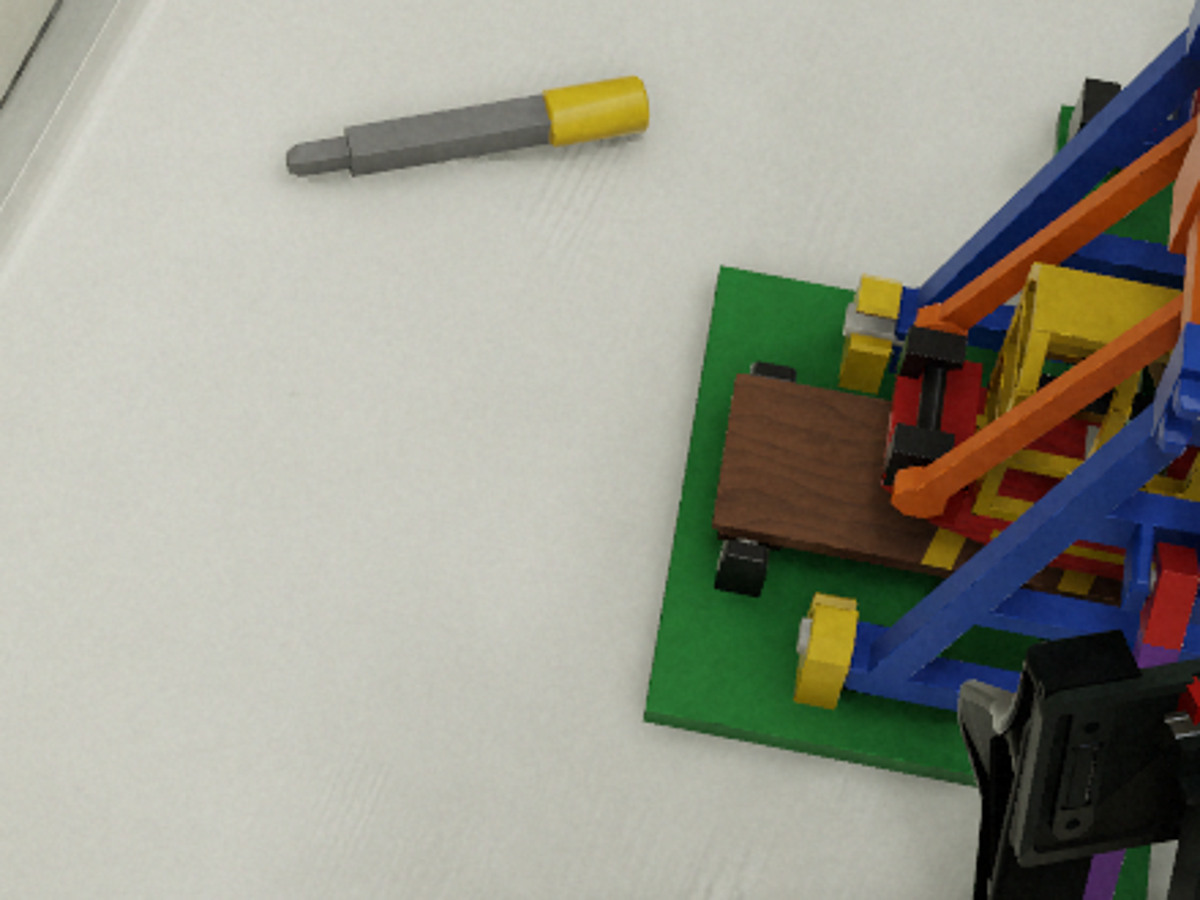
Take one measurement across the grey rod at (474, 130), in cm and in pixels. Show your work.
Actual span ≈ 11.8 cm
Edges: (286, 162), (648, 101)
Span in pixels = sqrt((648 - 286)^2 + (162 - 101)^2) = 367 px
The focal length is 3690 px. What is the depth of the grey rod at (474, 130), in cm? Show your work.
Depth = focal length * actual span / span in pixels = 3690 * 11.8 / 367 = 118.6 cm
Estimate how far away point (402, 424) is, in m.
1.137
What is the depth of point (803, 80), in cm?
121.8
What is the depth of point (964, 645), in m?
1.093
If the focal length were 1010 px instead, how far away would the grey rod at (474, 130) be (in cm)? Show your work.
Depth = focal length * actual span / span in pixels = 1010 * 11.8 / 367 = 32.5 cm
